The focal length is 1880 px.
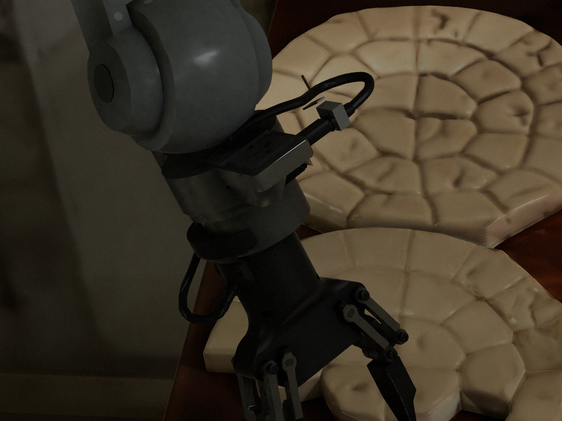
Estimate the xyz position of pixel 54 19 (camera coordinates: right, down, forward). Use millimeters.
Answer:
(-245, -207, 2031)

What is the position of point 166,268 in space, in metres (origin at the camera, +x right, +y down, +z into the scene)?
(-0.139, 0.070, 2.276)

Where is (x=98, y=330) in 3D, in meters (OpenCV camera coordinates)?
(-0.230, 0.151, 2.374)

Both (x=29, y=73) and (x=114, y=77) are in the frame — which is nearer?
(x=114, y=77)

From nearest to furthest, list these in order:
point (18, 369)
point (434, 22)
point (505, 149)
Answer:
point (505, 149)
point (434, 22)
point (18, 369)

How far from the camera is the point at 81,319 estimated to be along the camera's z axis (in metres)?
2.365

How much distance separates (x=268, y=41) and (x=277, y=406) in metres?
0.568

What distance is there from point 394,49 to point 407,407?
0.453 m

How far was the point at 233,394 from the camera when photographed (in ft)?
4.363

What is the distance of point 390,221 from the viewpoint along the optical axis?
1412 mm

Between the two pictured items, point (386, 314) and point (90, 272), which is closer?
point (386, 314)

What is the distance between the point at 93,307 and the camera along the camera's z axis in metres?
2.345

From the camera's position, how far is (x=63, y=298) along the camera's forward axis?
2.342 metres

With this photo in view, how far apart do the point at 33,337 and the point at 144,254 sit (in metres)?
0.231

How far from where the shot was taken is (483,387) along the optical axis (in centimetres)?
127.9

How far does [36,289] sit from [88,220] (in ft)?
0.497

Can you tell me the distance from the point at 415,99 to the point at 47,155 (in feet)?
2.512

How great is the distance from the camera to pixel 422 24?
157.5 centimetres

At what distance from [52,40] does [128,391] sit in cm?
56.9

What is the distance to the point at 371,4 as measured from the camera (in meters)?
1.642

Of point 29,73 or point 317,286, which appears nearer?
point 317,286

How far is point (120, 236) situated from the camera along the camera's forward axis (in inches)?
88.57

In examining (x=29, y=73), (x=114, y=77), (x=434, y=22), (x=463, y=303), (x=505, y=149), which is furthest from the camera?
(x=29, y=73)
